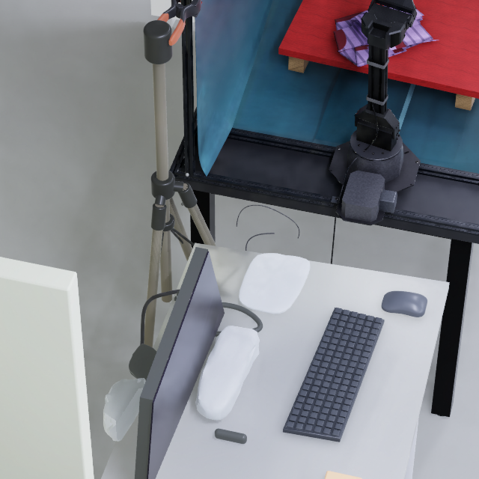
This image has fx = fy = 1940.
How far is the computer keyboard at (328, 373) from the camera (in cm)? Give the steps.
True size ≈ 12.0 cm
Opposite edges: (309, 366), (360, 385)
Apparent size = √((360 − 309)² + (385 − 366)²) = 54 px
Distance from the camera = focal length × true size / apparent size = 1940 × 12.0 / 54 = 431.1 cm
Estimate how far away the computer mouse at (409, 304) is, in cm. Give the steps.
True size ≈ 9.9 cm
Opposite edges: (383, 299), (426, 307)
Apparent size = √((426 − 383)² + (307 − 299)²) = 44 px
Distance from the camera = focal length × true size / apparent size = 1940 × 9.9 / 44 = 436.5 cm
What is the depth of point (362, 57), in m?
4.777
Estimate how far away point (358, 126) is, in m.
4.508
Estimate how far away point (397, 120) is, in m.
4.468
